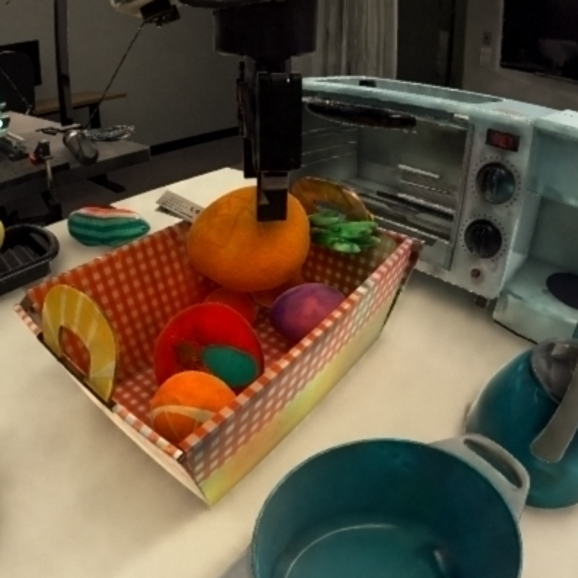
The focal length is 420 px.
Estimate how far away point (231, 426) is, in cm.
18.3
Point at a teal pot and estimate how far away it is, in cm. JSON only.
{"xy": [334, 545], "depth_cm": 19.9}
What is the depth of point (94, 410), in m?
0.285
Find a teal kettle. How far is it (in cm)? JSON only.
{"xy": [553, 456], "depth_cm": 18.7}
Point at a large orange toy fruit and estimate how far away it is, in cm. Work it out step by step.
Location: (222, 234)
Edge pixels: (187, 242), (372, 232)
Apparent span = sqrt((372 - 187)**2 + (242 - 232)**2) = 185 px
True span ~ 14.7 cm
Distance = focal length * true span / apparent span = 420 * 14.7 / 185 = 33.4 cm
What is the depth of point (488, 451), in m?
0.173
